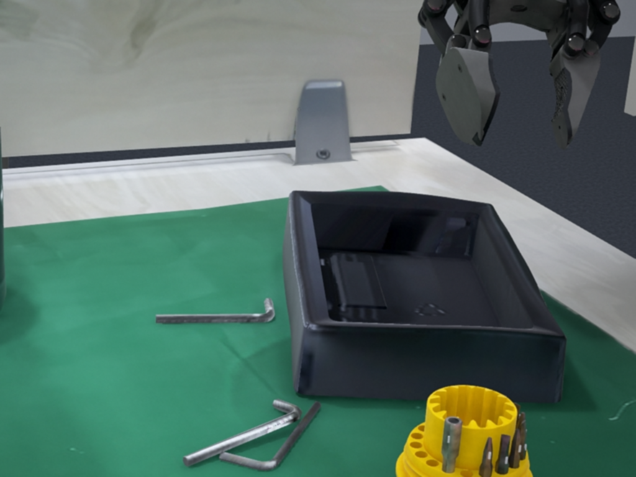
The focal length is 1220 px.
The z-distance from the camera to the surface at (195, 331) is 59.5 cm.
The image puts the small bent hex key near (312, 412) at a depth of 52.2 cm.
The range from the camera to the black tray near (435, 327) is 53.5 cm.
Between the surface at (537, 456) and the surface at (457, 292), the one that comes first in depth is the surface at (537, 456).
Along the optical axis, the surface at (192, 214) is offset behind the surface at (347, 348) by 21.7 cm.
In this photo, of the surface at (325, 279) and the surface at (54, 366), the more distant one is the surface at (325, 279).
